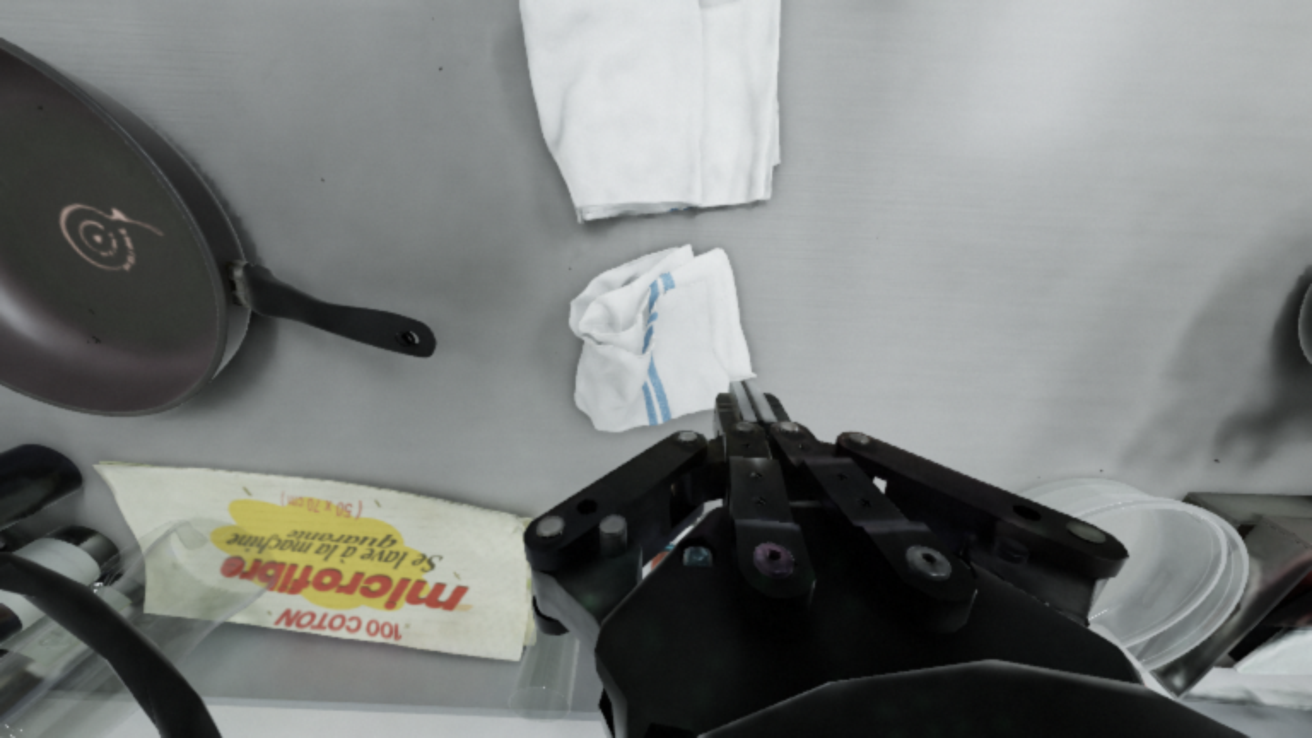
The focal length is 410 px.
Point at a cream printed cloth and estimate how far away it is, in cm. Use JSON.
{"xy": [354, 574], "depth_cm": 55.1}
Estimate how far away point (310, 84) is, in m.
0.331
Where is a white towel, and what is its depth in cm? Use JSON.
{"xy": [646, 311], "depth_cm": 35.9}
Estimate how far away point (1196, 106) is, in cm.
32.7
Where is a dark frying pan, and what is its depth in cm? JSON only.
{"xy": [128, 330], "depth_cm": 41.6}
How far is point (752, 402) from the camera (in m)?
0.144
